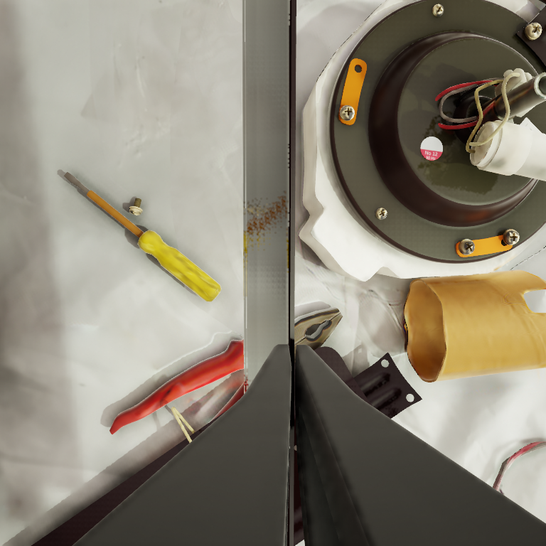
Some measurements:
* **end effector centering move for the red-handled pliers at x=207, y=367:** 0.056 metres left, then 0.153 metres down
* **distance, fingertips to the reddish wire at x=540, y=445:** 0.392 metres
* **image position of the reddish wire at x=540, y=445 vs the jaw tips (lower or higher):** lower
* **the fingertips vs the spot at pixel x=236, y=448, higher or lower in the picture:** higher
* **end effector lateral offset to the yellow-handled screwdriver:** 0.098 metres left
